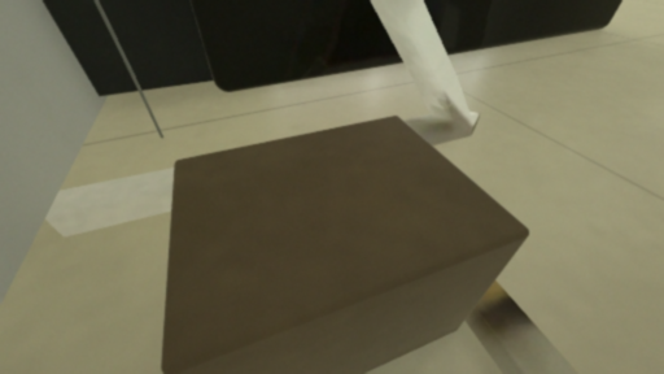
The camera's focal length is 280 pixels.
How far does the point at (423, 148) lie from the point of view of this shot? I need it in millimeters. Just the number.
=> 212
Looking at this photo, what's the depth of the point at (324, 240)? I need it in millimeters. Just the number.
=> 149
How far back from the lens is the brown box @ (300, 243)? I need it in millimeters. Just the number.
=> 148
